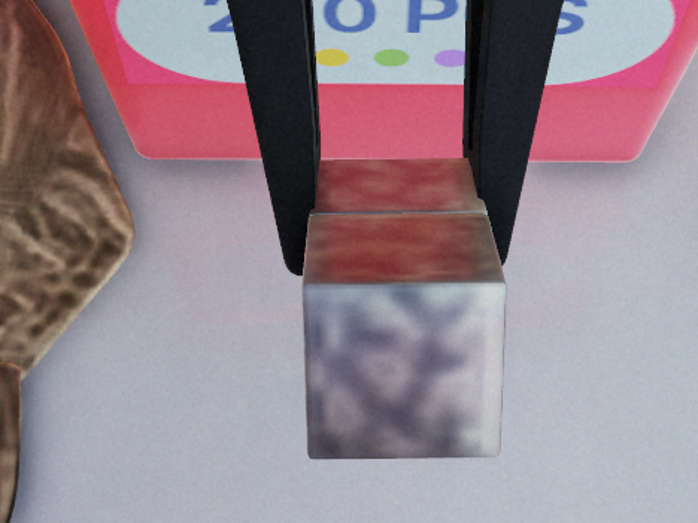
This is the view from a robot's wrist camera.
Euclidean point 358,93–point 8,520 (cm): 12.6
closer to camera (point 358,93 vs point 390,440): point 390,440
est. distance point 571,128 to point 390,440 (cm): 19.2
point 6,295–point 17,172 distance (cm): 3.1
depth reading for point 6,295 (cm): 31.4
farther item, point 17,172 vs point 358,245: point 17,172
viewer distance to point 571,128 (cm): 31.0
